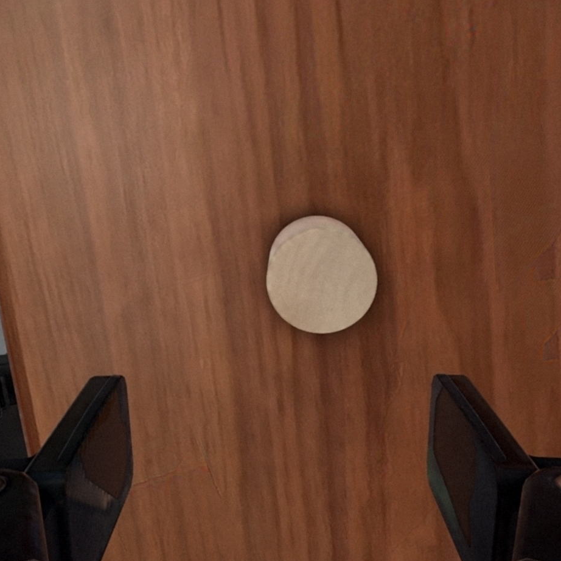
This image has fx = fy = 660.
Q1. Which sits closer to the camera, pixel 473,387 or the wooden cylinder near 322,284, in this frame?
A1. pixel 473,387

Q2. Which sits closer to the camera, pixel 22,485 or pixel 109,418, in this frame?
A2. pixel 22,485

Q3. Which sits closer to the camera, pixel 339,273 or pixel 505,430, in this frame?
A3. pixel 505,430

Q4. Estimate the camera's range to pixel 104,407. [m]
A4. 0.107

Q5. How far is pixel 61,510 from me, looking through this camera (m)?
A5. 0.087

